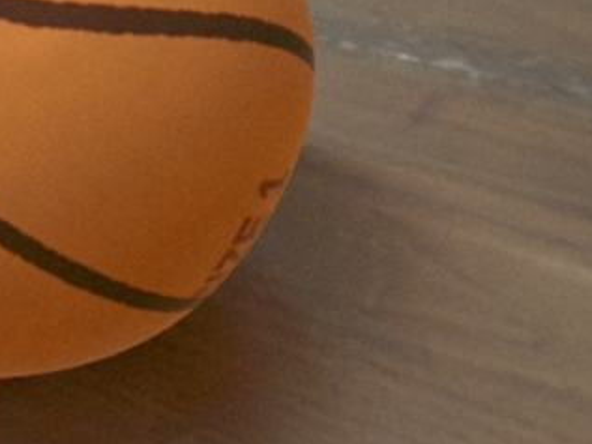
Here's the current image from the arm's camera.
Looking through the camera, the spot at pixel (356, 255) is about 20.9 cm away.
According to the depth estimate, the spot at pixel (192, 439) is 16.9 cm from the camera.
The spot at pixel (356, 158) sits 23.8 cm from the camera.
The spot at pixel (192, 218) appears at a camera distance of 13.5 cm.
